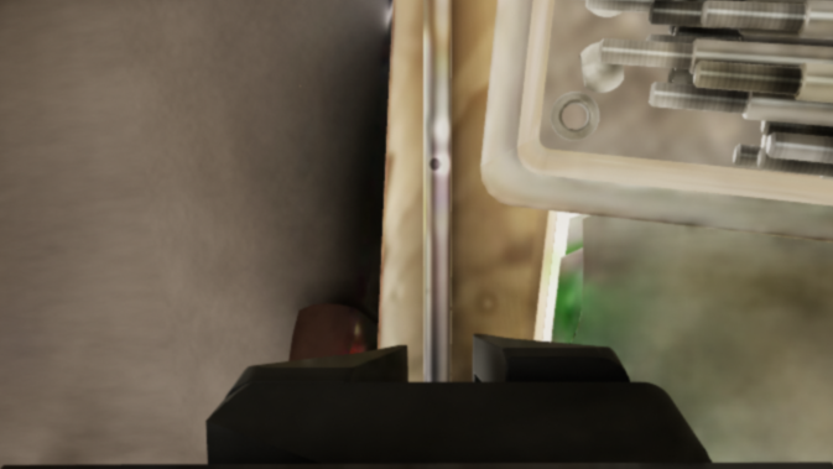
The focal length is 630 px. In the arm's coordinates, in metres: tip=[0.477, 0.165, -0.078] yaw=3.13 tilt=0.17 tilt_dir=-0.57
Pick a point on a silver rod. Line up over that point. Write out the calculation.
Silver rod: pixel (432, 145)
Going straight down, the gripper lands at: (443, 356)
Error right in the image: about -0.004 m
Error up in the image: about 0.061 m
Image right, in the arm's axes = (cos(yaw), sin(yaw)) = (cos(3.13), sin(3.13)) = (-1.000, 0.012)
Image up, in the arm's axes = (-sin(yaw), cos(yaw)) = (-0.012, -1.000)
Move = error right * image right + error up * image up = -0.004 * (-1.000, 0.012) + 0.061 * (-0.012, -1.000) = (0.003, -0.061) m
Target = tip + move = (0.477, 0.165) + (0.003, -0.061) = (0.480, 0.104) m
Distance to move = sqrt(0.003^2 + (-0.061)^2) = 0.061 m
Lined up before moving (within 0.02 m)? 0.061 >= 0.02, so no
